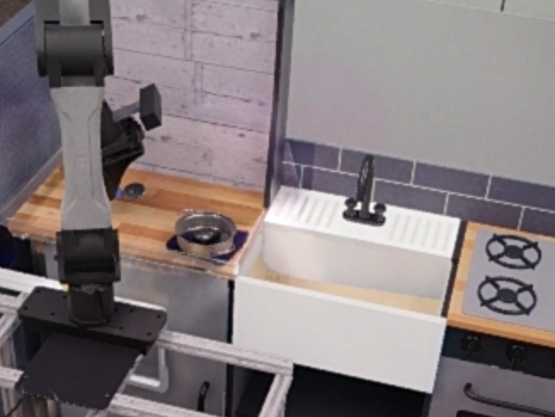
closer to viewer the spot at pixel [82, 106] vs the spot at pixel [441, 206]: the spot at pixel [82, 106]
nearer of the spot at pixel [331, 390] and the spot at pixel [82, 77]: the spot at pixel [82, 77]
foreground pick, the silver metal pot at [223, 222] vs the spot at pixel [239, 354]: the spot at pixel [239, 354]
